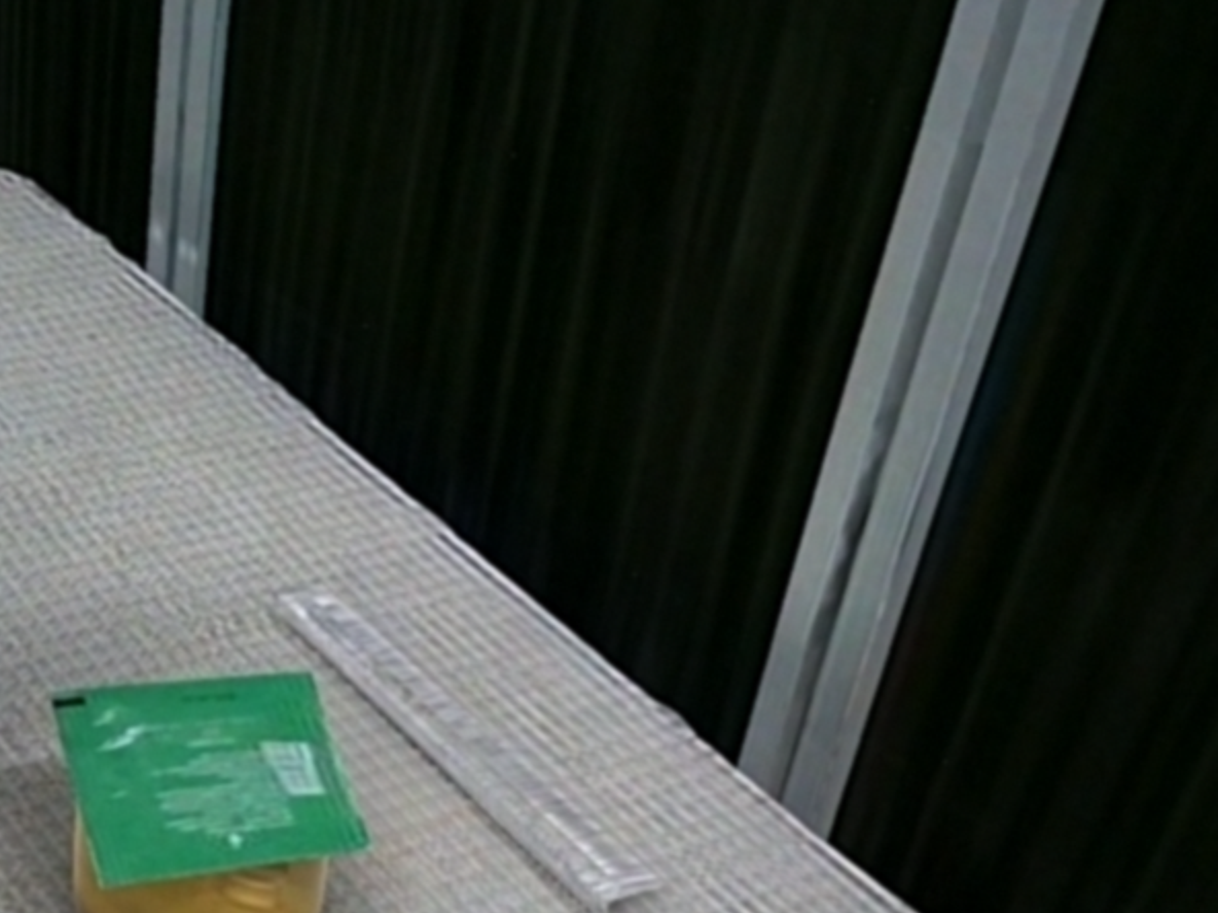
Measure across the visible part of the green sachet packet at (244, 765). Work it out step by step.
Actual size ≈ 9.2 cm
Endpoints: (74, 790), (337, 752)
Apparent size = √((337 - 74)² + (790 - 752)²) = 266 px
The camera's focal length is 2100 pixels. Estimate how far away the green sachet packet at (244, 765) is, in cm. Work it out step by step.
Depth = focal length · actual size / apparent size = 2100 · 9.2 / 266 = 72.6 cm
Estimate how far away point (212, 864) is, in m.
0.690
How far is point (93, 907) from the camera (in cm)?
72.5
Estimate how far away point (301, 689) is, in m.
0.772
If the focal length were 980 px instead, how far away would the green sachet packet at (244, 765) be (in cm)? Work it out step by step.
Depth = focal length · actual size / apparent size = 980 · 9.2 / 266 = 33.9 cm
